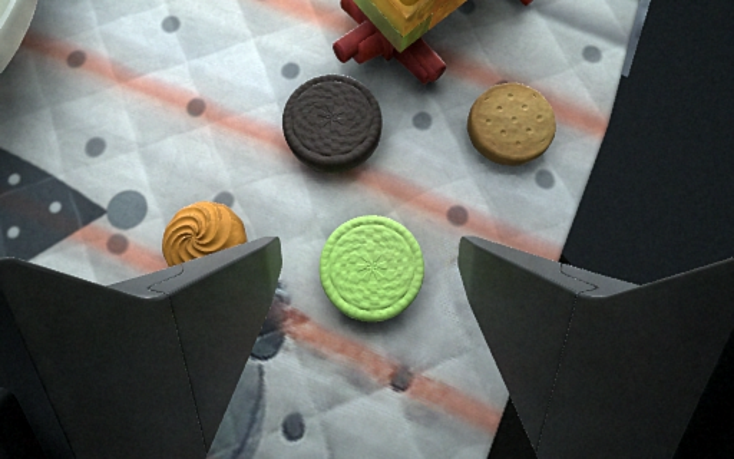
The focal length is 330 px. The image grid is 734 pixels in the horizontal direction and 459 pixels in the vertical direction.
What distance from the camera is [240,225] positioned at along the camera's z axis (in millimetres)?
134

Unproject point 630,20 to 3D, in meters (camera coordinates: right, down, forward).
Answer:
(0.127, -0.101, 0.158)

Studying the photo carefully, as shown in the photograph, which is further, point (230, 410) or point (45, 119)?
point (45, 119)

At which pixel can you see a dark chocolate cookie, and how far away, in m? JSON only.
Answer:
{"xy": [343, 134], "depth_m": 0.136}

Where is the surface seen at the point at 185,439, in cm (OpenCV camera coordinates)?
(-3.3, 3.8, 5.9)

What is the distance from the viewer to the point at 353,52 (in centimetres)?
14.0

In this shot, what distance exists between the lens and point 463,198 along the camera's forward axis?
0.142 meters

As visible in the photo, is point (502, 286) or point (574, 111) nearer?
point (502, 286)

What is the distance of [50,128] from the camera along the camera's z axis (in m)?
0.147

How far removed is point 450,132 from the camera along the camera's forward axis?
0.147 m

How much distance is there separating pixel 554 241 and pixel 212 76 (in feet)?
0.555

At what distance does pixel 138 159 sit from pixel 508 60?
0.174 meters

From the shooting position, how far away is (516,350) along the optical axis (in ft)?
0.235

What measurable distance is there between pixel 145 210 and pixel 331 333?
0.095 meters

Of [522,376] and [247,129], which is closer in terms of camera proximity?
[522,376]

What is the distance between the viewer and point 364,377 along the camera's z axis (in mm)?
128

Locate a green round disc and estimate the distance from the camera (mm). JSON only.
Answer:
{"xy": [380, 287], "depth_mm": 125}

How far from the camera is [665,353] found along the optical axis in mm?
40

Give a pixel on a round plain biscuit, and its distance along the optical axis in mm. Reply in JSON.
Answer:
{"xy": [503, 131], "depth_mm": 140}
